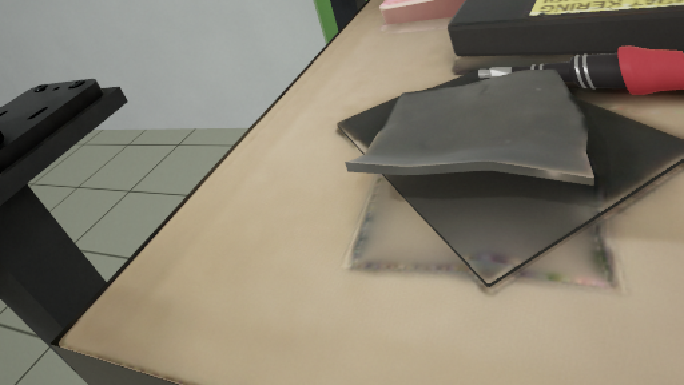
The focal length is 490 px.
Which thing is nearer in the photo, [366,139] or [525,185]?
[525,185]

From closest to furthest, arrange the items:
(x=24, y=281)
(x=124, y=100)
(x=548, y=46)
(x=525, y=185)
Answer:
(x=525, y=185), (x=548, y=46), (x=24, y=281), (x=124, y=100)

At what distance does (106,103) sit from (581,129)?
297mm

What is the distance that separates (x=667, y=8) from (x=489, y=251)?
0.143 m

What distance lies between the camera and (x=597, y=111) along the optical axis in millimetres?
192

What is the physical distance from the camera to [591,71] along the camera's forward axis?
0.660 feet

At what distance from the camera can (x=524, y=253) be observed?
14.6 cm

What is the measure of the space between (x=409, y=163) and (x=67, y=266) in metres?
0.271

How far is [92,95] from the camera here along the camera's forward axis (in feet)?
1.087

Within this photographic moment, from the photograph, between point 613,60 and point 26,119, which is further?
point 26,119

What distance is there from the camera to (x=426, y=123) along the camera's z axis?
196 millimetres

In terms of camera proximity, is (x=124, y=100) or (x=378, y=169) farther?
(x=124, y=100)

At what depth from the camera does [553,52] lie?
0.780 ft

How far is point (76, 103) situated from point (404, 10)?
8.67 inches

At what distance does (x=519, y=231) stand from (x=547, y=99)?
0.060 meters

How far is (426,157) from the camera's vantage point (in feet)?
0.570

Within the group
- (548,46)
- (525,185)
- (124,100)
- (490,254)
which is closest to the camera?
(490,254)

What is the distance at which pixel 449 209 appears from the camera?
170mm

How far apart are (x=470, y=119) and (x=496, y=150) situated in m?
0.028

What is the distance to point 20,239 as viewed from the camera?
0.303 m

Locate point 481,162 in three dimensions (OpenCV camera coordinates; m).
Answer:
(0.043, -0.009, 0.154)

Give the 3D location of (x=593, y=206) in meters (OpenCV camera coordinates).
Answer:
(0.078, 0.004, 0.154)

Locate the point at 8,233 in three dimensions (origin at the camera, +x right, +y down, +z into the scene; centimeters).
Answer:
(-20.0, 2.4, 29.6)
